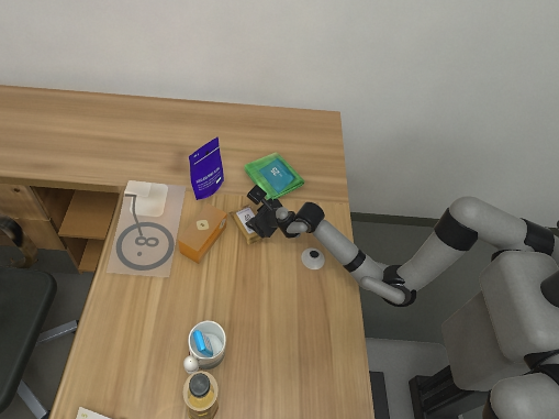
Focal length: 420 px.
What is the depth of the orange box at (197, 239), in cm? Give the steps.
True size ≈ 16.7 cm
Edges: (185, 256), (219, 210)
Apparent size = sqrt((219 - 185)^2 + (256 - 210)^2) = 57 px
Depth = focal length * true size / apparent size = 420 * 16.7 / 57 = 123.1 cm
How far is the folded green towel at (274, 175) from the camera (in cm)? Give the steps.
True size ≈ 15.9 cm
Edges: (261, 158), (288, 193)
Apparent size = sqrt((288 - 261)^2 + (193 - 158)^2) = 44 px
Depth = focal length * true size / apparent size = 420 * 15.9 / 44 = 151.8 cm
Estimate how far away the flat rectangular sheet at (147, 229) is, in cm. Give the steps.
True size ≈ 18.8 cm
Edges: (117, 224), (176, 235)
Apparent size = sqrt((176 - 117)^2 + (235 - 224)^2) = 60 px
Depth = focal length * true size / apparent size = 420 * 18.8 / 60 = 131.6 cm
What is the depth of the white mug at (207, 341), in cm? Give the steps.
True size ≈ 11.7 cm
Edges: (202, 369), (211, 321)
Apparent size = sqrt((211 - 202)^2 + (369 - 321)^2) = 49 px
Depth = focal length * true size / apparent size = 420 * 11.7 / 49 = 100.3 cm
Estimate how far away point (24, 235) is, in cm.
149.5
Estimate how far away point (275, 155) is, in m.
1.484
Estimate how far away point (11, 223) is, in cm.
145.7
